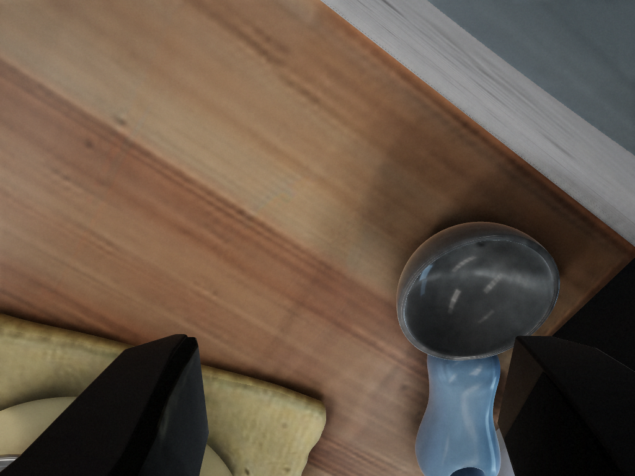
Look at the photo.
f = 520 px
<question>How far into the scene is the spot at (x=338, y=246), counting from the camera? In cm, please. No need to be exact. Spell it out.</question>
<answer>Thirteen centimetres</answer>
<question>How far into the scene is the spot at (x=168, y=416), counting from the camera? In cm, please. No need to be exact. Spell it out.</question>
<answer>Seven centimetres</answer>
<question>How far into the scene is the grey scoop seen at (x=450, y=313), counting from the camera? In cm, please. No need to be exact. Spell it out.</question>
<answer>Thirteen centimetres</answer>
<question>How far into the scene is the spot at (x=272, y=423), counting from the camera? In cm, please. No need to be exact. Spell it out.</question>
<answer>Fifteen centimetres</answer>
<question>How far into the scene is the spot at (x=163, y=451), counting from the camera? In cm, please. No need to be exact. Spell it out.</question>
<answer>Six centimetres</answer>
<question>How far into the scene is the spot at (x=618, y=320), counting from the camera? In cm, please. No need to be exact. Spell it out.</question>
<answer>Thirteen centimetres</answer>
